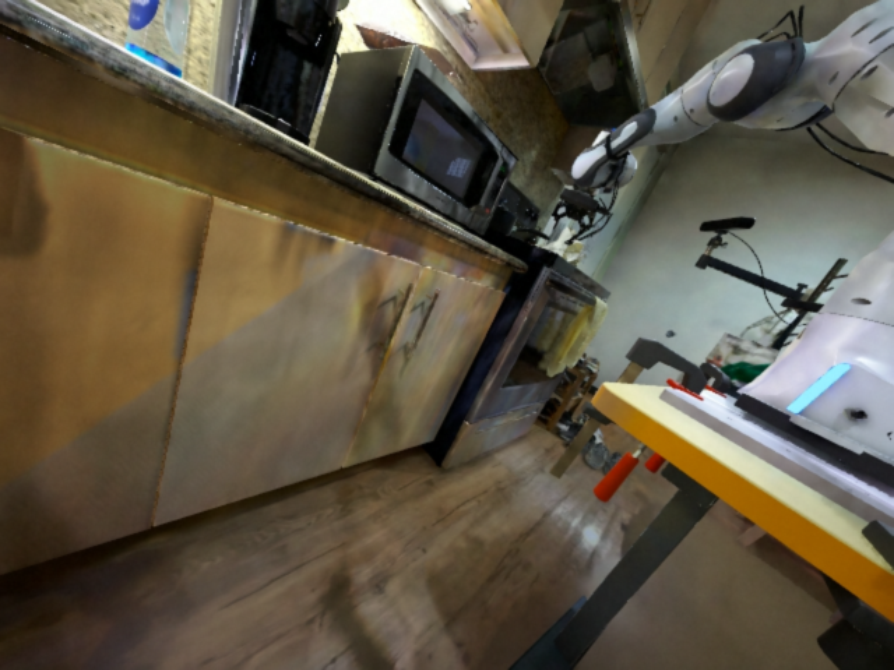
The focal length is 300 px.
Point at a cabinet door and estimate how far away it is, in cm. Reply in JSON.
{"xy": [314, 295], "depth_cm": 57.6}
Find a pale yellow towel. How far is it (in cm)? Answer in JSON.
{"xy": [576, 332], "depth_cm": 129.4}
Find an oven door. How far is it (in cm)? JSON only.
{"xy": [537, 341], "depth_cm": 114.2}
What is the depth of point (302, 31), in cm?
55.4
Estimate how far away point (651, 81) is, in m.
1.483
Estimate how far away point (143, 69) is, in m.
0.305
